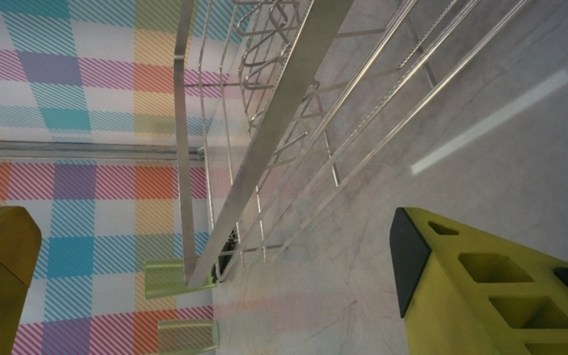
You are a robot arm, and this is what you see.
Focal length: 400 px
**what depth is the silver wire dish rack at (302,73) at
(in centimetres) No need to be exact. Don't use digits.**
Fifteen centimetres.

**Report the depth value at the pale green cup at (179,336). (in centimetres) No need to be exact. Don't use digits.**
Seventy-eight centimetres.

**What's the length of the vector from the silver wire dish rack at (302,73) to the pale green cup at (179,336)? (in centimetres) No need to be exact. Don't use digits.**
Seventy-five centimetres.

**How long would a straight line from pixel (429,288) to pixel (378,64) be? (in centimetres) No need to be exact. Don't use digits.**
Twenty-four centimetres.

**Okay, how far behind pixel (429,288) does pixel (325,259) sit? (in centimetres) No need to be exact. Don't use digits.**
Twenty-nine centimetres.

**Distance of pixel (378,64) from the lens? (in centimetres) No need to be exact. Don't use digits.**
Twenty-nine centimetres.

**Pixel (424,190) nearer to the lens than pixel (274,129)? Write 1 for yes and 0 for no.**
0

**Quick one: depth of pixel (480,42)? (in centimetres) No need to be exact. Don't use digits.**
Seventeen centimetres.

